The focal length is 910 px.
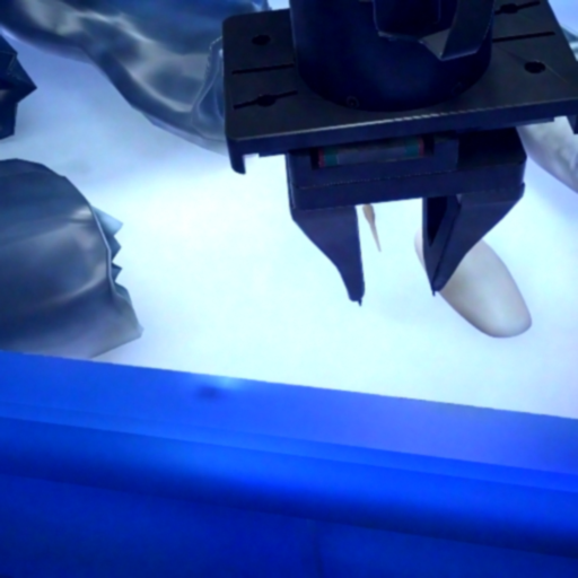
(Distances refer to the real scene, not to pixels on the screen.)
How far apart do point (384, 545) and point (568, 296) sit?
16.1 cm

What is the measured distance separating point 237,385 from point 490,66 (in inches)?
5.08

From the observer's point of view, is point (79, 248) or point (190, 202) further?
point (190, 202)

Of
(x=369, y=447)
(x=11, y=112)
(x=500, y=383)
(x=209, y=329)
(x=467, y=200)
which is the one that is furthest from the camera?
(x=11, y=112)

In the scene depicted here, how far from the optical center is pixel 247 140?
0.813 feet

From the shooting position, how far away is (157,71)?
414 mm

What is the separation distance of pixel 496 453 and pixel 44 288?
20.4 cm

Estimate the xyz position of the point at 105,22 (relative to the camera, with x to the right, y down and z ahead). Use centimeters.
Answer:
(-8.9, -13.0, 44.3)

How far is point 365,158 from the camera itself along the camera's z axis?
0.254m

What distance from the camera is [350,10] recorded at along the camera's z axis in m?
0.228

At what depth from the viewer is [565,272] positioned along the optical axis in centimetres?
35.0

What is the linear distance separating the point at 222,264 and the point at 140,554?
0.486 feet

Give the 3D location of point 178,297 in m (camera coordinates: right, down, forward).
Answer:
(-0.044, 0.003, 0.361)

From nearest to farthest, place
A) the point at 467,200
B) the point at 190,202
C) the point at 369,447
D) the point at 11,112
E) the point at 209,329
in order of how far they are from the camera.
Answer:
the point at 369,447 → the point at 467,200 → the point at 209,329 → the point at 190,202 → the point at 11,112

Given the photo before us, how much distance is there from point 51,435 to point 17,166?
192 mm

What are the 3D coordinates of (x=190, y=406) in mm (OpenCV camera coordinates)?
(-20, 24, 183)

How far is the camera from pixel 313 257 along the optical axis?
0.369 metres

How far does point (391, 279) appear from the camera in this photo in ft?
1.168

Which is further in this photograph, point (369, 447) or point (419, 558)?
point (419, 558)

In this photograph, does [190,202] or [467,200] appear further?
[190,202]

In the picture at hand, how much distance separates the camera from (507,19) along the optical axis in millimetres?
273

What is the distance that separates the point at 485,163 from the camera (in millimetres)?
260

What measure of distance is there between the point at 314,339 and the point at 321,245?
60 mm
